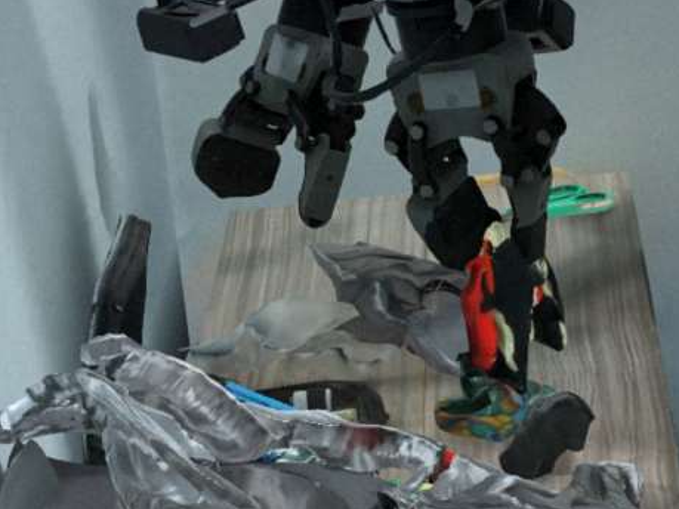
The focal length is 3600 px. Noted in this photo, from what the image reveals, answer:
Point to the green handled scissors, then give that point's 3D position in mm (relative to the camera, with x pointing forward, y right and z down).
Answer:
(556, 206), at (2565, 155, -34)

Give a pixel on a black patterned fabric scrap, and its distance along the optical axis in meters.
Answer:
(506, 324), 1.909 meters

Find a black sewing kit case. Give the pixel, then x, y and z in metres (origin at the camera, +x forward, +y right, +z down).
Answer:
(114, 293), at (1.997, -0.125, 0.022)

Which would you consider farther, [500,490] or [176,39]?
[176,39]

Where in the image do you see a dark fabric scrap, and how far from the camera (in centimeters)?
(537, 453), 202.9 centimeters

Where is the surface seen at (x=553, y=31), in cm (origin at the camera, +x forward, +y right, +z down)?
(197.3, 11.8, -12.2)

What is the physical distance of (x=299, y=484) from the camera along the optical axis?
1808mm

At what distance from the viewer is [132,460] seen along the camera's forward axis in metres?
1.613

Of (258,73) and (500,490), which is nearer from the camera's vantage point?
(500,490)

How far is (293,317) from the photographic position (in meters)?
2.252

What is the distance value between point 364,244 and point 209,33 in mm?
254

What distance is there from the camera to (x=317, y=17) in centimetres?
222.0

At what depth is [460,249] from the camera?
6.330ft

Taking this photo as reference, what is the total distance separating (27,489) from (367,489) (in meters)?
0.238

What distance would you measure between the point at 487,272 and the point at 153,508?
0.395m

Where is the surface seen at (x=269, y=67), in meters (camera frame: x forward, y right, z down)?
(2.251, -0.044, -0.117)

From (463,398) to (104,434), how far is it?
1.786 feet

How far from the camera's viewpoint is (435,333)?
225.9cm

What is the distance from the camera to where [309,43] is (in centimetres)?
222.0

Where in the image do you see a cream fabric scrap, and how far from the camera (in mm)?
[305,346], 2253 mm

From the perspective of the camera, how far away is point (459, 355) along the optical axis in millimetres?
2117

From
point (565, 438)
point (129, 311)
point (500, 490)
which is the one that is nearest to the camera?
point (500, 490)
